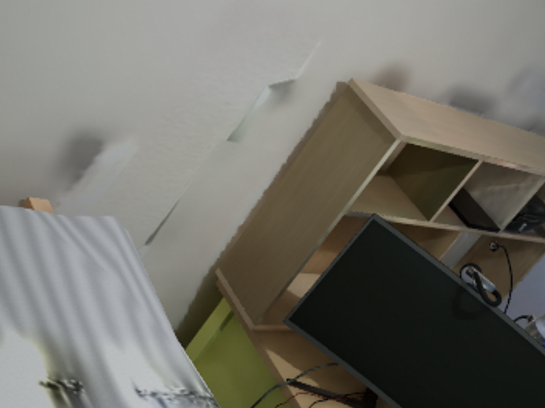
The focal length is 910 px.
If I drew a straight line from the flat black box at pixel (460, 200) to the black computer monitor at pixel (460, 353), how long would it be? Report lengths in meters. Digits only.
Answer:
0.71
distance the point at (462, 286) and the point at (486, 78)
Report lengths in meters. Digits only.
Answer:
0.80
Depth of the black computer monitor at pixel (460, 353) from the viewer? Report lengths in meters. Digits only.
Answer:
2.47
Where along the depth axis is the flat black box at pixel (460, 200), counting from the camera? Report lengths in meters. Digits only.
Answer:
3.03
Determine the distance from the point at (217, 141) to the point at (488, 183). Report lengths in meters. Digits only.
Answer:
1.09
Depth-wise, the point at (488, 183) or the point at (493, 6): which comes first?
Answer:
point at (493, 6)
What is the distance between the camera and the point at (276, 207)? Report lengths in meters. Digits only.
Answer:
2.67
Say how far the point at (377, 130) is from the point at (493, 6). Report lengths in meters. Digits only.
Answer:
0.58
